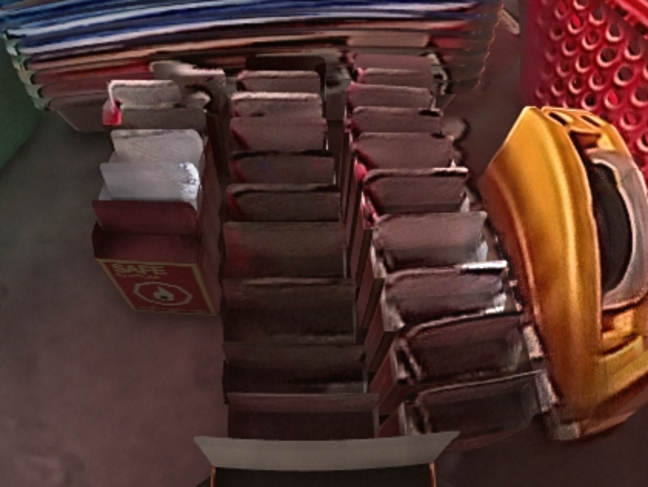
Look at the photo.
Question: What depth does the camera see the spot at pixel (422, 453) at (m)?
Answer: 0.096 metres

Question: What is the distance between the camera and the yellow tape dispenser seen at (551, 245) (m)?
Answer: 0.225 metres

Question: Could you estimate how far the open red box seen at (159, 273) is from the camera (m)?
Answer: 0.224 metres

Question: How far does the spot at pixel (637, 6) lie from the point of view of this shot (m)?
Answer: 0.182 metres

